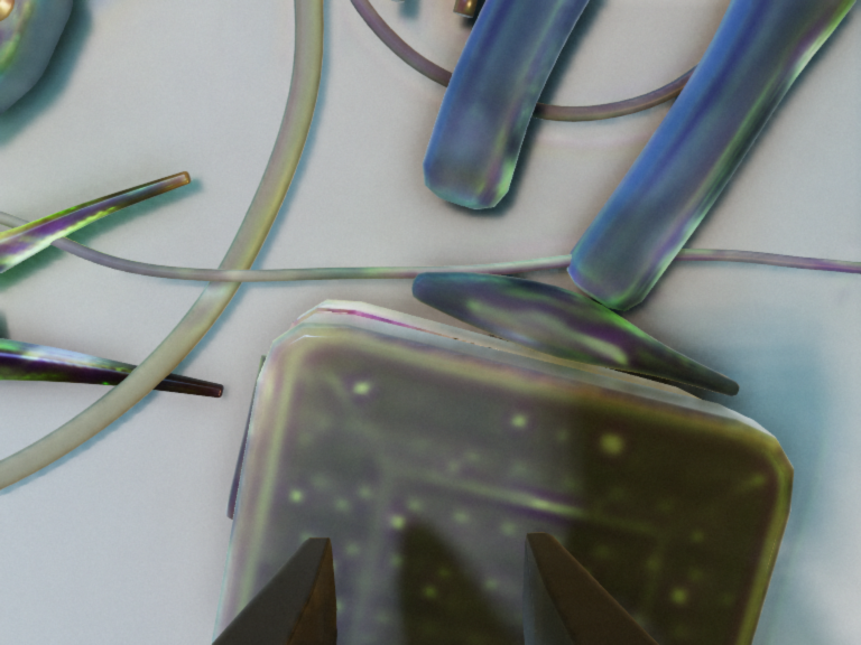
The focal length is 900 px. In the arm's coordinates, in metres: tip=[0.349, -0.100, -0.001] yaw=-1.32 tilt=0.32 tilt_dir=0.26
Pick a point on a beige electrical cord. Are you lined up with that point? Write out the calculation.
Beige electrical cord: pixel (305, 28)
Spot straight below the gripper: (427, 480)
Gap right in the image: about -0.021 m
Gap up in the image: about 0.078 m
Image right, in the arm's axes = (cos(yaw), sin(yaw)) = (cos(-1.32), sin(-1.32)) = (0.248, -0.969)
Image up, in the arm's axes = (-sin(yaw), cos(yaw)) = (0.969, 0.248)
Move = gap right * image right + gap up * image up = -0.021 * (0.248, -0.969) + 0.078 * (0.969, 0.248) = (0.070, 0.040) m
Goal = tip + move = (0.349, -0.100) + (0.070, 0.040) = (0.419, -0.060) m
Length of the move = sqrt(0.070^2 + 0.040^2) = 0.081 m
Lined up (within 0.02 m)? 0.081 >= 0.02, so no
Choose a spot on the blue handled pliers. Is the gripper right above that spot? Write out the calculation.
Blue handled pliers: pixel (674, 176)
Spot straight below the gripper: (427, 480)
Gap right in the image: about 0.045 m
Gap up in the image: about 0.049 m
Image right, in the arm's axes = (cos(yaw), sin(yaw)) = (cos(-1.32), sin(-1.32)) = (0.248, -0.969)
Image up, in the arm's axes = (-sin(yaw), cos(yaw)) = (0.969, 0.248)
Move = gap right * image right + gap up * image up = 0.045 * (0.248, -0.969) + 0.049 * (0.969, 0.248) = (0.059, -0.031) m
Goal = tip + move = (0.349, -0.100) + (0.059, -0.031) = (0.408, -0.131) m
Length of the move = sqrt(0.059^2 + (-0.031)^2) = 0.067 m
Lined up (within 0.02 m)? 0.067 >= 0.02, so no
